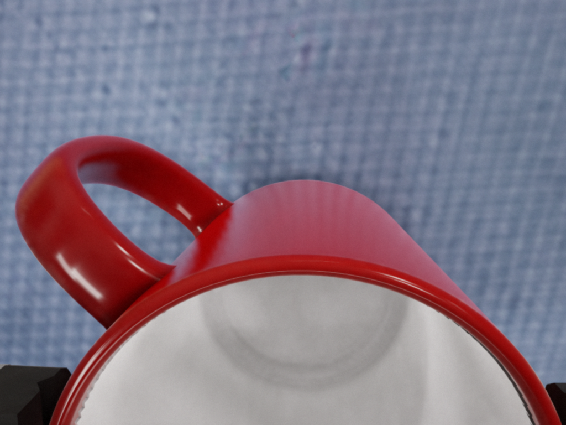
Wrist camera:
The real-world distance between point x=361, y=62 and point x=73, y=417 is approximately 116 mm.
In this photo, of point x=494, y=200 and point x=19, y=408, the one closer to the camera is point x=19, y=408.
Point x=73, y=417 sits 70 mm from the camera.
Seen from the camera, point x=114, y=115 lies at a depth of 156 mm.
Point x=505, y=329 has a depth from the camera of 163 mm.
